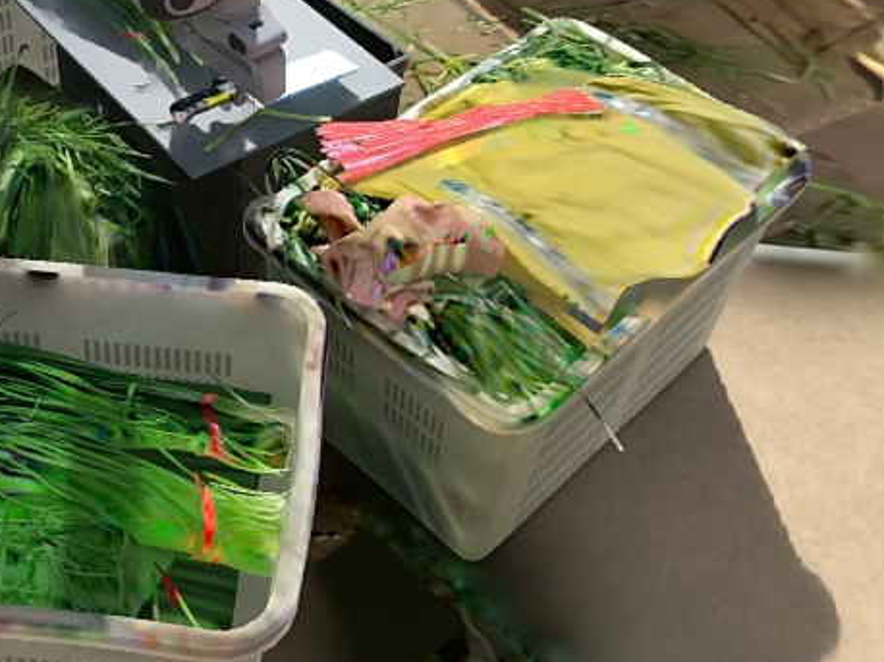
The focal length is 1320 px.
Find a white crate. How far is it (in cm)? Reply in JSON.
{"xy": [524, 458], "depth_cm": 155.9}
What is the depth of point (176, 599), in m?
1.472
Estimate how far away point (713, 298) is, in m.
1.821
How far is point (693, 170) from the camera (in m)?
1.675
